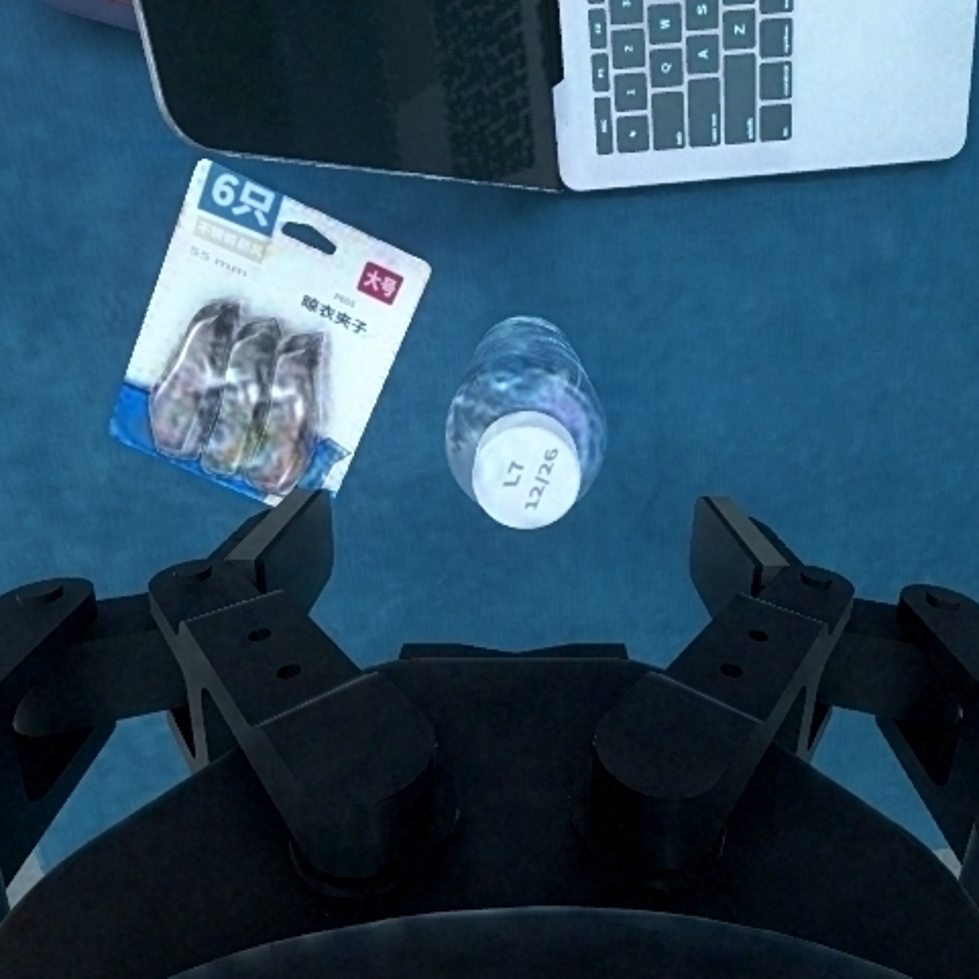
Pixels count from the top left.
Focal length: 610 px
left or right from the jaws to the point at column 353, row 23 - left
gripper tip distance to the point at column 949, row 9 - 341 millimetres
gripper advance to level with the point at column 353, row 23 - 76 millimetres
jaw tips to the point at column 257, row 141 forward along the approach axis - 38 millimetres
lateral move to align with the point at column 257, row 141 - left: 66 millimetres
